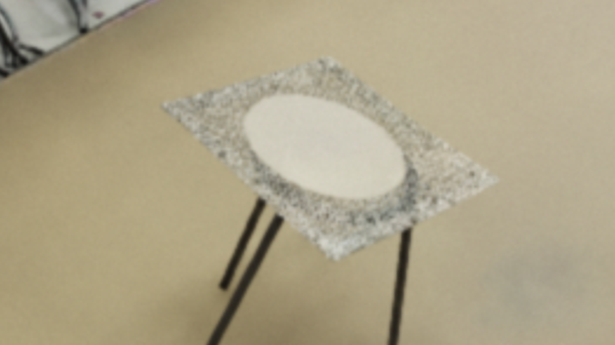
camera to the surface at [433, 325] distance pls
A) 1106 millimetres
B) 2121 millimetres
A) 1106 millimetres
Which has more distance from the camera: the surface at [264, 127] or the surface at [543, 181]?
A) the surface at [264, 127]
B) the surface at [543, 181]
B) the surface at [543, 181]
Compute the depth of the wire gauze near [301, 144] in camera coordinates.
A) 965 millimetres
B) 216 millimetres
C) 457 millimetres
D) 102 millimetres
A) 965 millimetres
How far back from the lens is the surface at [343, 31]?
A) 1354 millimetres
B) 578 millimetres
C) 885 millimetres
A) 1354 millimetres
